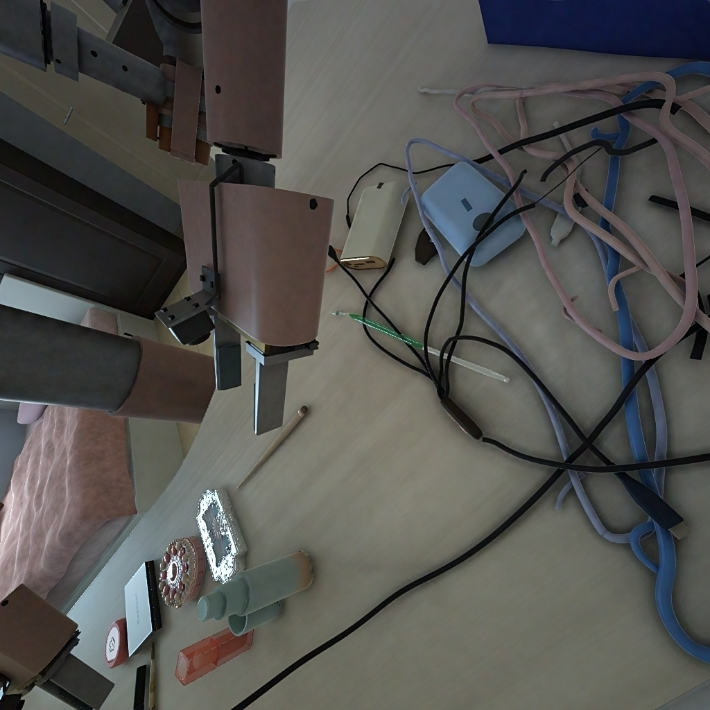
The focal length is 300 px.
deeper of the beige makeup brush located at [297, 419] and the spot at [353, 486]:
beige makeup brush located at [297, 419]
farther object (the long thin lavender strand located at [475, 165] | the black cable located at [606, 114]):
long thin lavender strand
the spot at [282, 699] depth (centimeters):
31
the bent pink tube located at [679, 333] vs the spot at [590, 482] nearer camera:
bent pink tube located at [679, 333]
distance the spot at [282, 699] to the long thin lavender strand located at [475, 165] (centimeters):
58
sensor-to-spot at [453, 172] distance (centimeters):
31
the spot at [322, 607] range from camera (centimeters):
31
